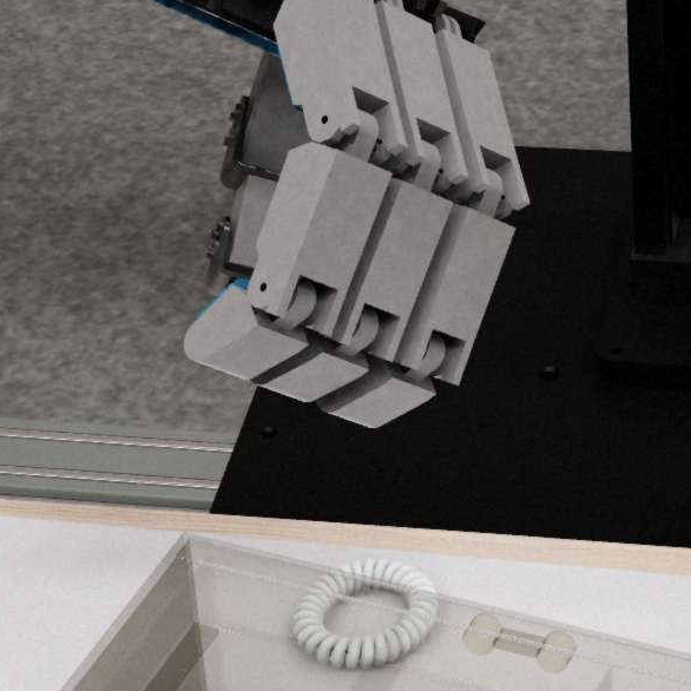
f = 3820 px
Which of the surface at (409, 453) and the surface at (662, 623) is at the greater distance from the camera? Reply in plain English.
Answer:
It would be the surface at (409, 453).
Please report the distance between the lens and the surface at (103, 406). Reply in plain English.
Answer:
2.59 metres.
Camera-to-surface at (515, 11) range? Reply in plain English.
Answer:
Its depth is about 2.99 metres.
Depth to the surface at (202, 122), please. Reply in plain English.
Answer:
Close to 2.89 metres.
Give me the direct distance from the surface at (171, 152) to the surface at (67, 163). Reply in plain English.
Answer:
I get 0.08 metres.
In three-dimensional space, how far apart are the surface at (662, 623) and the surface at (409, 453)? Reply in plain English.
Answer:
I'd say 0.56 metres.
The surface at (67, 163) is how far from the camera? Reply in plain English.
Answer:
2.85 metres.
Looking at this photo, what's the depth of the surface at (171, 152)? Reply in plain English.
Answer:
Close to 2.85 metres.
